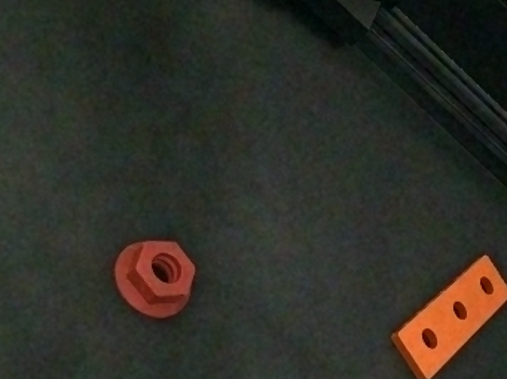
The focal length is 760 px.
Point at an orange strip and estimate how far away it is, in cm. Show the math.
Position in the image: (454, 335)
Edges: (434, 297), (469, 337)
Size in the image = sqrt((469 - 434)^2 + (337 - 297)^2) = 53 px
Physical size ≈ 3.1 cm
Distance from the camera = focal length * physical size / size in the image = 760 * 3.1 / 53 = 44.5 cm
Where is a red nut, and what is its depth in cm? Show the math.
Position in the image: (130, 271)
Edges: (114, 279), (191, 279)
Size in the image = 191 - 114 = 77 px
Physical size ≈ 3.0 cm
Distance from the camera = focal length * physical size / size in the image = 760 * 3.0 / 77 = 29.6 cm
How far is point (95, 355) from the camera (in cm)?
28.9
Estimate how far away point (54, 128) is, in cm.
31.7
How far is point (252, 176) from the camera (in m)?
0.379
